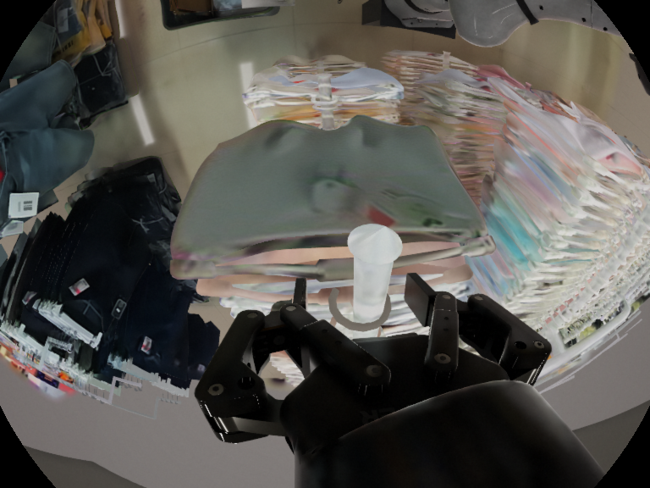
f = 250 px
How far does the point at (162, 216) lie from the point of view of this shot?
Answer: 147.7 centimetres
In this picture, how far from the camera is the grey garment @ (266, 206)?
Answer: 23.7 centimetres
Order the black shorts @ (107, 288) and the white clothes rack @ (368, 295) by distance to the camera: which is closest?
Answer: The white clothes rack
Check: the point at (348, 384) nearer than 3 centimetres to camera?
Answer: No
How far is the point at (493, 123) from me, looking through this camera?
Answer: 46.5 centimetres
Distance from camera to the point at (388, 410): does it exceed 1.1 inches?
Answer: Yes
